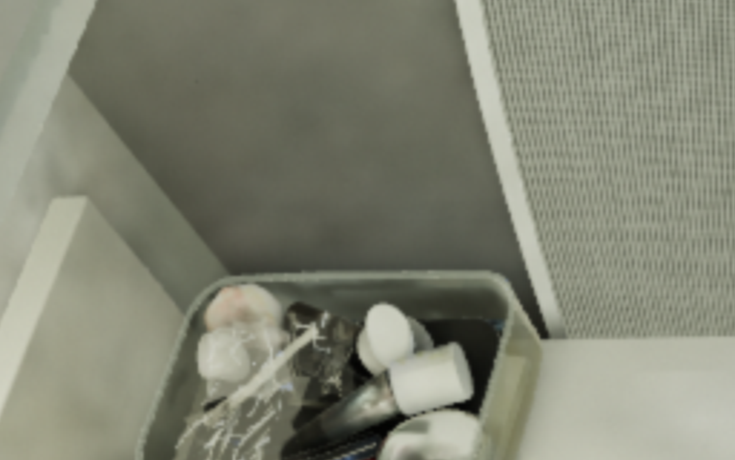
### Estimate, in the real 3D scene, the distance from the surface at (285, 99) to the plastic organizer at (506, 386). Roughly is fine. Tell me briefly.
Best guess: 8 inches.

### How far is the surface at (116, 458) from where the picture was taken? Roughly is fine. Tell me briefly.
About 42 inches from the camera.

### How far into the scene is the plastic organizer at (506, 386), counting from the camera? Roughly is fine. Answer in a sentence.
It's 40 inches away.

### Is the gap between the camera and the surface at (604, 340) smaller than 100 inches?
Yes.

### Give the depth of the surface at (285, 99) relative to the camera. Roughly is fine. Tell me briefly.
Close to 39 inches.

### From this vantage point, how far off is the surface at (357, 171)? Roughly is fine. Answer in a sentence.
It's about 40 inches away.

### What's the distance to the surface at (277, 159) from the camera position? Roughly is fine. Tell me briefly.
41 inches from the camera.

